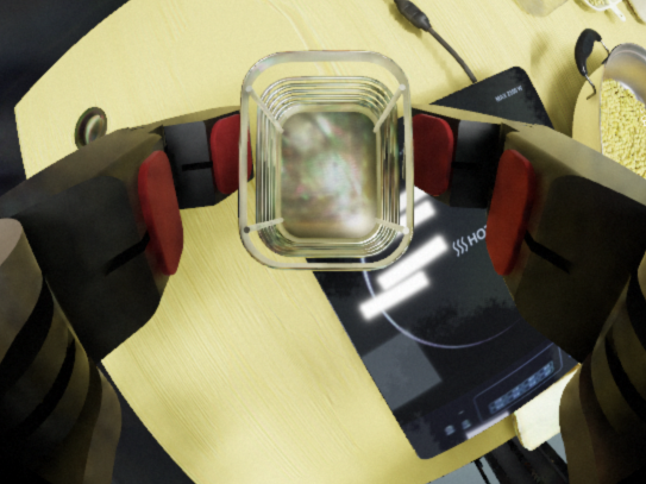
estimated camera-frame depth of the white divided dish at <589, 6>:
24.7 cm
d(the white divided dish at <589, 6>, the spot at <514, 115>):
30.8 cm
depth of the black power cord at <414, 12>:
24.9 cm
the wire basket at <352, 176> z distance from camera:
21.7 cm
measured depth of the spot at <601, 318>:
5.0 cm
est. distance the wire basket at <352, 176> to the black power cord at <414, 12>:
20.0 cm
